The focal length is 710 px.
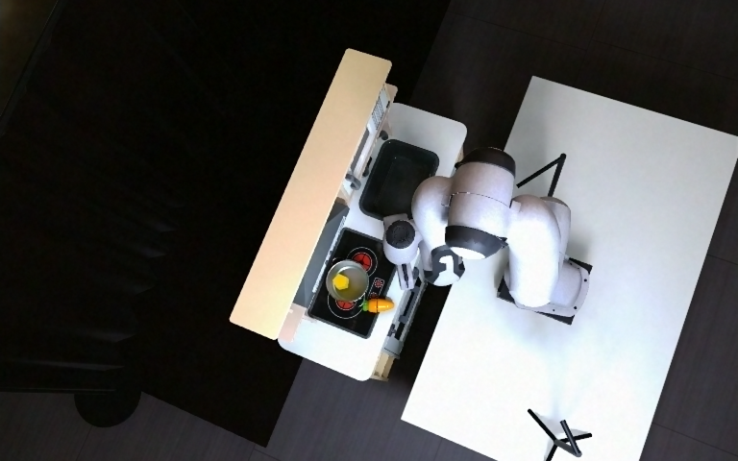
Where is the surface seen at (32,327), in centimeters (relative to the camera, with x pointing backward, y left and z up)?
(-216.1, 101.8, -29.5)

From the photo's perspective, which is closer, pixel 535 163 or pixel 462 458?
pixel 535 163

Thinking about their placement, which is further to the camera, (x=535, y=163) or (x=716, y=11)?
(x=716, y=11)

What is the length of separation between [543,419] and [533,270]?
2.126 ft

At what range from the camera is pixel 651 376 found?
1968 millimetres

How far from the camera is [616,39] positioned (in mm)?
2665

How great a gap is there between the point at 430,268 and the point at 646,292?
723mm

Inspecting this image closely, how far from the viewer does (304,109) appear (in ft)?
9.14

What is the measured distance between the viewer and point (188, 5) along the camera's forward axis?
2403 millimetres

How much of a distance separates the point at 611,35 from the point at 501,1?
1.432 ft

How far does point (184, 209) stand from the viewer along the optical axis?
9.072ft

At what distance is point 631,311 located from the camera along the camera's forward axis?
201.6 centimetres

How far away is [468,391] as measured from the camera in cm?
203.3

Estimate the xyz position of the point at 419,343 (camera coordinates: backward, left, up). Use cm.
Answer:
(-251.8, -17.8, -39.8)

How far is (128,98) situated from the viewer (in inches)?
87.02

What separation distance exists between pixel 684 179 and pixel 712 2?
0.96m

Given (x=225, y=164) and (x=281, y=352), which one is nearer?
(x=281, y=352)
